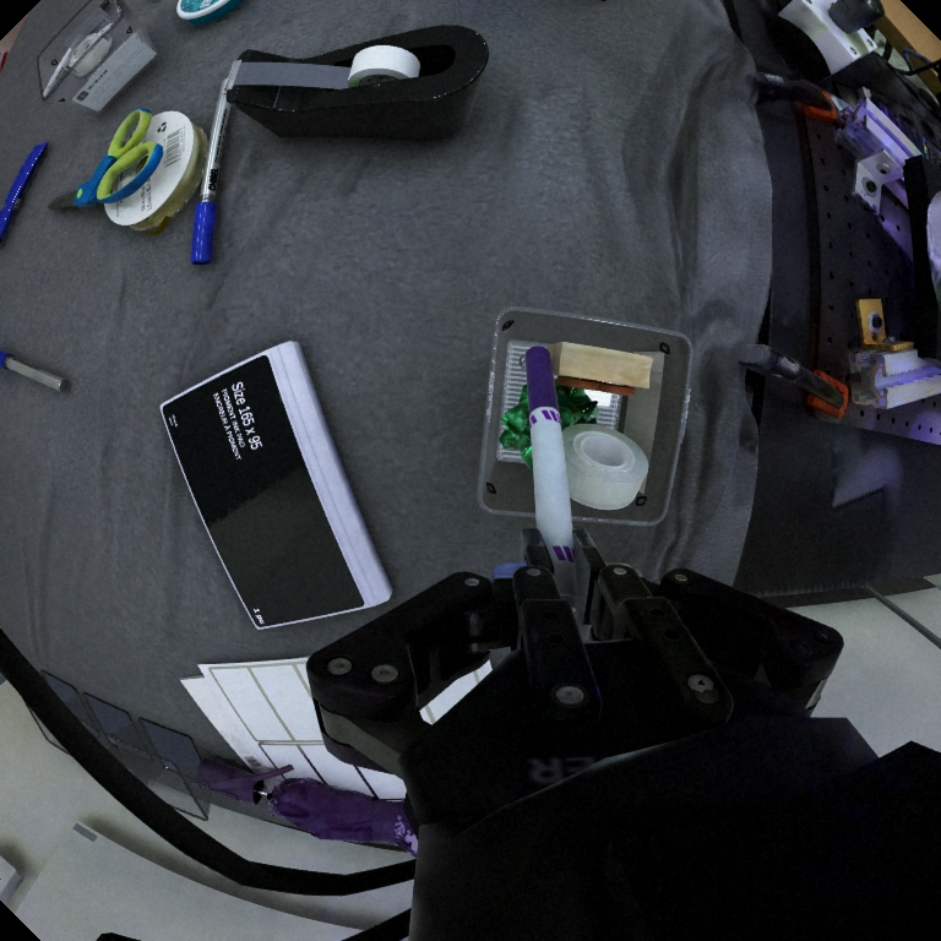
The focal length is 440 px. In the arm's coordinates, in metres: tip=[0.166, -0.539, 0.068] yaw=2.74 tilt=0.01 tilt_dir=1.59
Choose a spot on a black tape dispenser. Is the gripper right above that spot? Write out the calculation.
Black tape dispenser: at (319, 97)
Spot straight below the gripper: (536, 508)
Error right in the picture ≈ -0.130 m
Error up in the picture ≈ 0.244 m
Picture right, in the arm's axes = (cos(yaw), sin(yaw)) = (cos(2.74), sin(2.74)) = (-0.920, 0.391)
Picture up, in the arm's axes = (-sin(yaw), cos(yaw)) = (-0.391, -0.920)
Move = error right · picture right + error up · picture up = -0.130 · (-0.920, 0.391) + 0.244 · (-0.391, -0.920) = (0.024, -0.275) m
New position = tip + move = (0.166, -0.539) + (0.024, -0.275) = (0.190, -0.814) m
Distance to move = √(0.024² + (-0.275)²) = 0.276 m
Lined up (within 0.02 m)? 0.276 ≥ 0.02, so no
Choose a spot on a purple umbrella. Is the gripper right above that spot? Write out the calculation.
Purple umbrella: at (379, 820)
Spot straight below the gripper: (536, 508)
Error right in the picture ≈ -0.124 m
Error up in the picture ≈ -0.371 m
Picture right, in the arm's axes = (cos(yaw), sin(yaw)) = (cos(2.74), sin(2.74)) = (-0.920, 0.391)
Picture up, in the arm's axes = (-sin(yaw), cos(yaw)) = (-0.391, -0.920)
Move = error right · picture right + error up · picture up = -0.124 · (-0.920, 0.391) + (-0.371) · (-0.391, -0.920) = (0.259, 0.293) m
New position = tip + move = (0.166, -0.539) + (0.259, 0.293) = (0.425, -0.246) m
Distance to move = √(0.259² + 0.293²) = 0.391 m
Lined up (within 0.02 m)? 0.391 ≥ 0.02, so no
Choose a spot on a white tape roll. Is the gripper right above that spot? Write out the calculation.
White tape roll: at (604, 458)
Spot straight below the gripper: (536, 508)
Error right in the picture ≈ 0.044 m
Error up in the picture ≈ 0.019 m
Picture right, in the arm's axes = (cos(yaw), sin(yaw)) = (cos(2.74), sin(2.74)) = (-0.920, 0.391)
Picture up, in the arm's axes = (-sin(yaw), cos(yaw)) = (-0.391, -0.920)
Move = error right · picture right + error up · picture up = 0.044 · (-0.920, 0.391) + 0.019 · (-0.391, -0.920) = (-0.048, 0.000) m
New position = tip + move = (0.166, -0.539) + (-0.048, 0.000) = (0.118, -0.539) m
Distance to move = √((-0.048)² + 0.000²) = 0.048 m
Lined up (within 0.02 m)? 0.048 ≥ 0.02, so no
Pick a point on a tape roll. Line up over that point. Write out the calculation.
Tape roll: at (382, 70)
Spot straight below the gripper: (536, 508)
Error right in the picture ≈ -0.087 m
Error up in the picture ≈ 0.246 m
Picture right, in the arm's axes = (cos(yaw), sin(yaw)) = (cos(2.74), sin(2.74)) = (-0.920, 0.391)
Picture up, in the arm's axes = (-sin(yaw), cos(yaw)) = (-0.391, -0.920)
Move = error right · picture right + error up · picture up = -0.087 · (-0.920, 0.391) + 0.246 · (-0.391, -0.920) = (-0.016, -0.260) m
New position = tip + move = (0.166, -0.539) + (-0.016, -0.260) = (0.150, -0.799) m
Distance to move = √((-0.016)² + (-0.260)²) = 0.260 m
Lined up before moving (within 0.02 m)? 0.260 ≥ 0.02, so no
